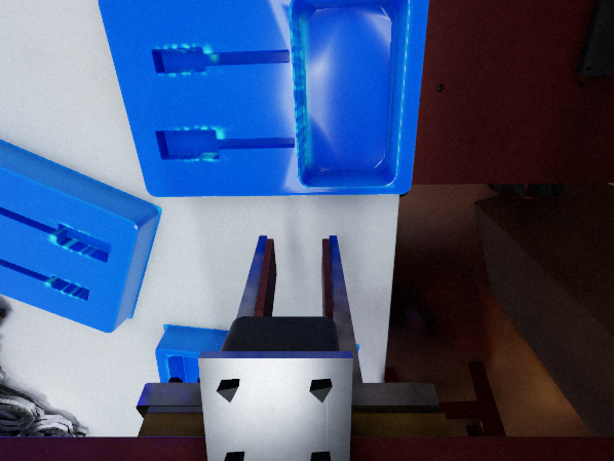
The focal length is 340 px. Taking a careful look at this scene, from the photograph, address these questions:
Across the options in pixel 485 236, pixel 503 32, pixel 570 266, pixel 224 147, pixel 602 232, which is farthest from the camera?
pixel 485 236

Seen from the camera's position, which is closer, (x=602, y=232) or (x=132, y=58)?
(x=132, y=58)

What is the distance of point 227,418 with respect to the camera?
0.203ft

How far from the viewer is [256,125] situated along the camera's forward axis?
16.4cm

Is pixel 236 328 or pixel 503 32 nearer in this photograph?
pixel 236 328

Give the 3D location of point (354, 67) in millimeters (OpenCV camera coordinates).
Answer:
(24, -82, 168)

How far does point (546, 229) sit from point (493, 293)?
15.32 inches

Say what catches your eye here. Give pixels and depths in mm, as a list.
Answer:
- blue plastic tray (92, 277): 212 mm

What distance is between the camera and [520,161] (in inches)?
23.99

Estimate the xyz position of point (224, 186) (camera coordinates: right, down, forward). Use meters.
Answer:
(-0.044, -0.023, 0.179)

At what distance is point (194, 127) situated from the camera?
0.166m

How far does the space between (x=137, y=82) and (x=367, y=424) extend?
17.0cm

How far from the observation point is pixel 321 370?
5.9 cm

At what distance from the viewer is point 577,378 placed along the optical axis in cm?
64.9

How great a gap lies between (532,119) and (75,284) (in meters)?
0.689

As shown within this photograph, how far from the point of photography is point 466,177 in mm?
629

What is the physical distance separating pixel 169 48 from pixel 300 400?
0.157 meters

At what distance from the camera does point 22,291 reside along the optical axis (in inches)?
8.72
